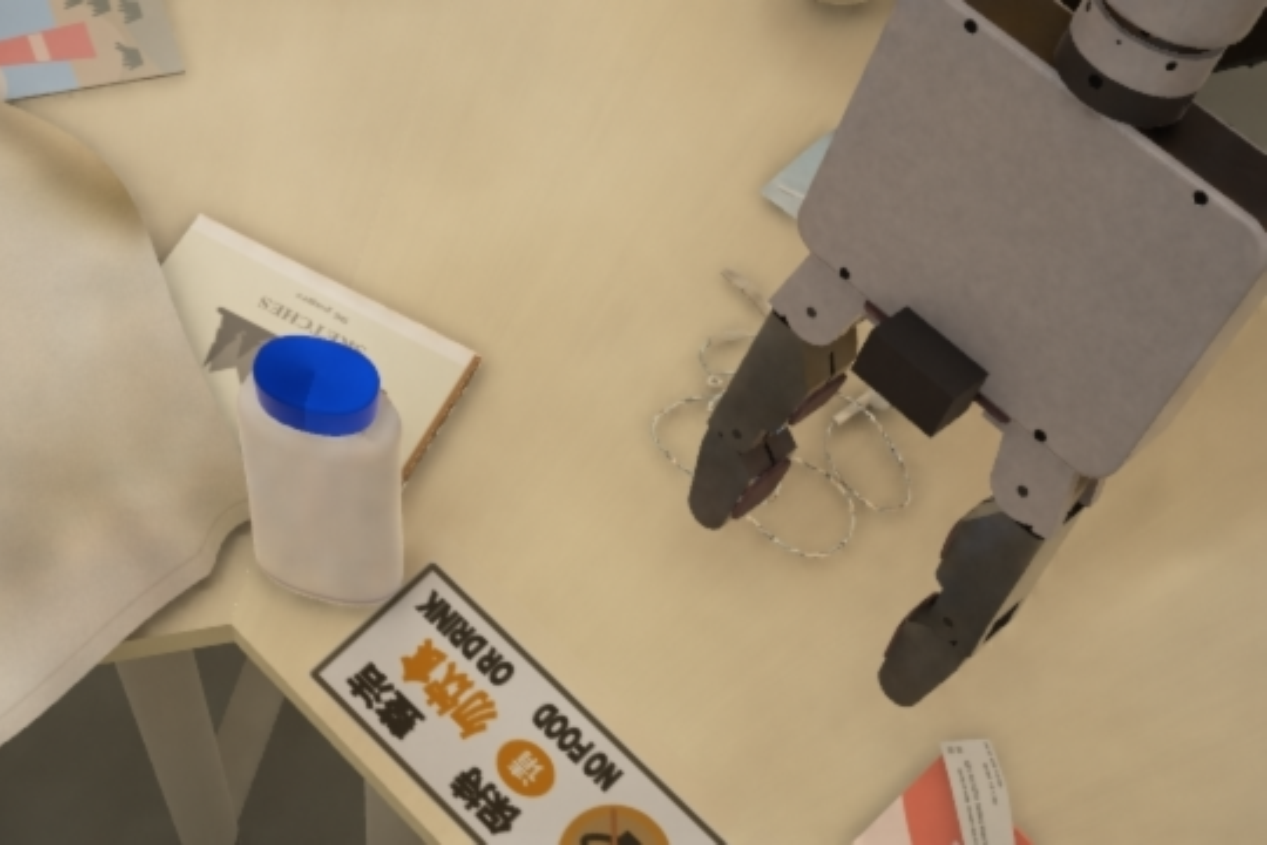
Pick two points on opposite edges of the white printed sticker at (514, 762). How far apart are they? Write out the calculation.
Actual span: about 8.4 cm
Opposite edges: (455, 824), (577, 697)
Apparent span = sqrt((577 - 455)^2 + (824 - 697)^2) = 176 px
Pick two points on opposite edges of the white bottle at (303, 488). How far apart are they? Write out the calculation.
Actual span: about 7.0 cm
Opposite edges: (248, 488), (401, 488)
Apparent span = 401 - 248 = 153 px
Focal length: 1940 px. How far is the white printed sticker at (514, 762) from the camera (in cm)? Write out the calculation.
Distance = focal length * actual span / apparent span = 1940 * 8.4 / 176 = 92.6 cm
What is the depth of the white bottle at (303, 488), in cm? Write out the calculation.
Distance = focal length * actual span / apparent span = 1940 * 7.0 / 153 = 88.8 cm
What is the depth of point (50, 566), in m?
0.922
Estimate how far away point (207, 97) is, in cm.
106.7
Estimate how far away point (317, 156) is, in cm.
105.4
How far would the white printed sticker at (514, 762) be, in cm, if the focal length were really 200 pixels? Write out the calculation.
Distance = focal length * actual span / apparent span = 200 * 8.4 / 176 = 9.5 cm
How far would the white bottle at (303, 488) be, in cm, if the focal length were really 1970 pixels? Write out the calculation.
Distance = focal length * actual span / apparent span = 1970 * 7.0 / 153 = 90.1 cm
